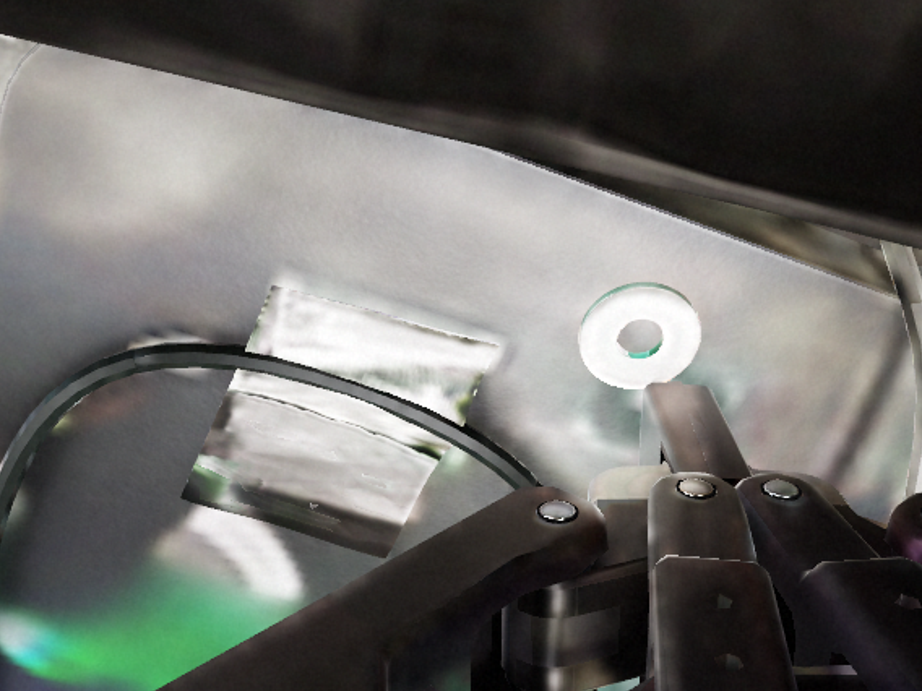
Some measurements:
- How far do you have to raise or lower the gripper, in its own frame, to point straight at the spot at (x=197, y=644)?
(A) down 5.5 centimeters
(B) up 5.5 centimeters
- A
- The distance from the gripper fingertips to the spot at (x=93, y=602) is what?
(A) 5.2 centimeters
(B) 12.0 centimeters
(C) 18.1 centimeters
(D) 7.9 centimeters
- B
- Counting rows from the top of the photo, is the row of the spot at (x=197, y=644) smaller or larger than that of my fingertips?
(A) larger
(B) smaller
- A
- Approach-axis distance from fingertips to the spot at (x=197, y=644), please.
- 2.1 centimeters
